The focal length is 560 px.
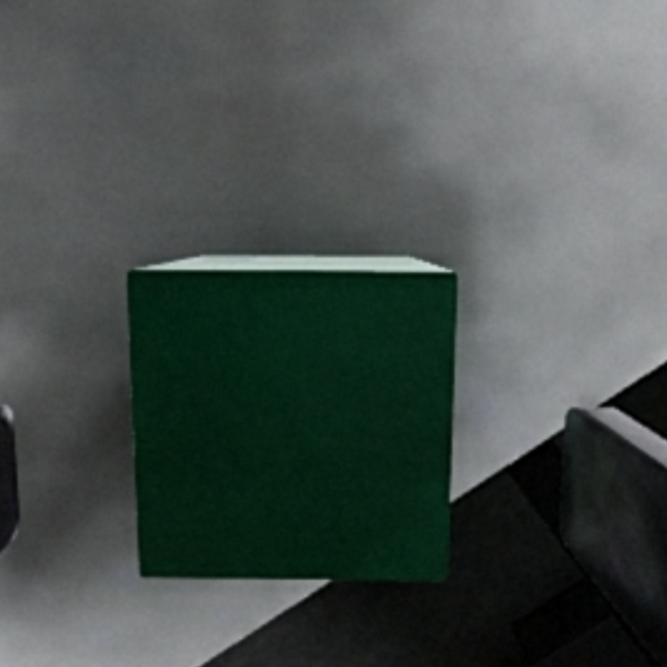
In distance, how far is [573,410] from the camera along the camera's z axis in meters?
0.084

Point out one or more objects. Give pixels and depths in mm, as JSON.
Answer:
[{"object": "green cube", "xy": [311, 445], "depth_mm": 86}]

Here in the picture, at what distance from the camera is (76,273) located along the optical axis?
131 millimetres

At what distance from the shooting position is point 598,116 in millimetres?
125

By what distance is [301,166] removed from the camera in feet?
0.414

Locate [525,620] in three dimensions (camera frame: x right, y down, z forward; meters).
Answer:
(0.316, 0.466, 0.963)

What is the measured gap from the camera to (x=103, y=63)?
0.121 metres

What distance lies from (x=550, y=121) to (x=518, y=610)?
102.4 centimetres

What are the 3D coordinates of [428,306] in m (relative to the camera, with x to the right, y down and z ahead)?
(0.014, -0.005, 0.082)

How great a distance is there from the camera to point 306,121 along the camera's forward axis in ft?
0.408

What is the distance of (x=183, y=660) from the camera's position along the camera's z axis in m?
0.150

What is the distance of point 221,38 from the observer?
0.121 m
